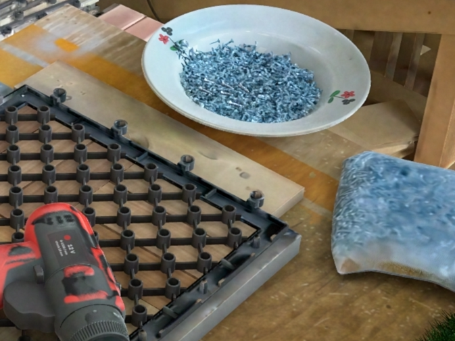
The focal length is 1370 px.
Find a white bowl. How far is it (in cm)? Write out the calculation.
Position in the image: (320, 44)
Endpoints: (142, 56), (370, 84)
Span in the image = √((370 - 142)² + (84 - 56)²) = 230 px
Actual span ≈ 21.6 cm
Distance from the camera = focal length × actual span / span in the image = 1370 × 21.6 / 230 = 128.7 cm
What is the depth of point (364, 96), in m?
1.261
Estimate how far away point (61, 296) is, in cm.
97.0
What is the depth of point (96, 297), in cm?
96.6
